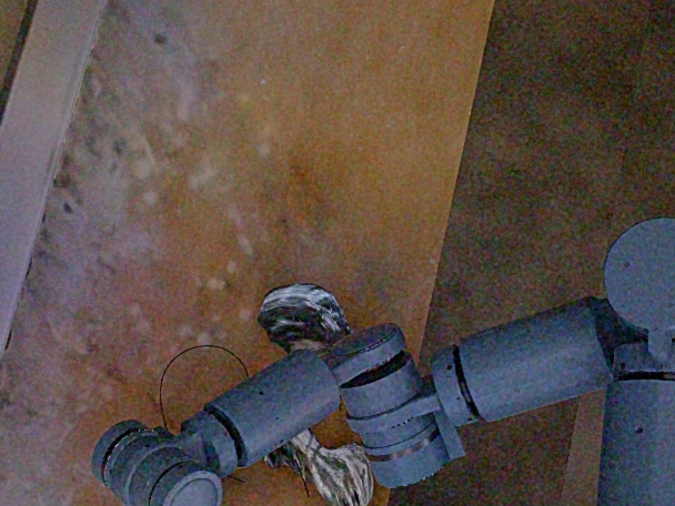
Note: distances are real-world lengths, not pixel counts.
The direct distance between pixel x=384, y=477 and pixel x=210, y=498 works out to 0.7 ft.
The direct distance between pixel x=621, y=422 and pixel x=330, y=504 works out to 1.6 ft.
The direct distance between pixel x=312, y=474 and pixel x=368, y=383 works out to 0.9 ft.
